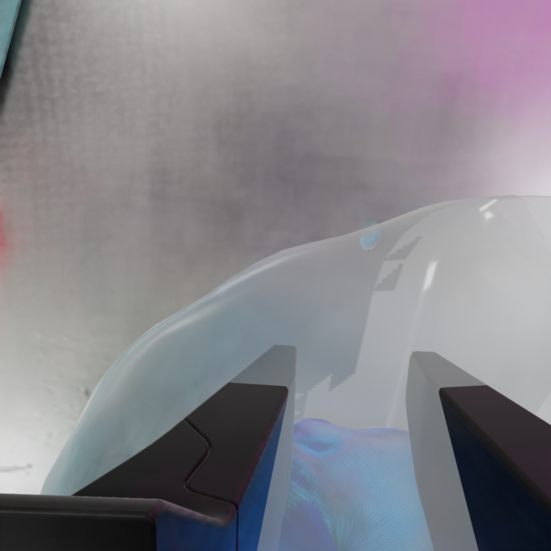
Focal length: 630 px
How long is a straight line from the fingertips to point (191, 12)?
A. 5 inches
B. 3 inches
B
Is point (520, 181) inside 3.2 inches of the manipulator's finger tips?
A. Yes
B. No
A
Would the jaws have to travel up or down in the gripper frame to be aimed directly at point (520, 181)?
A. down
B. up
B
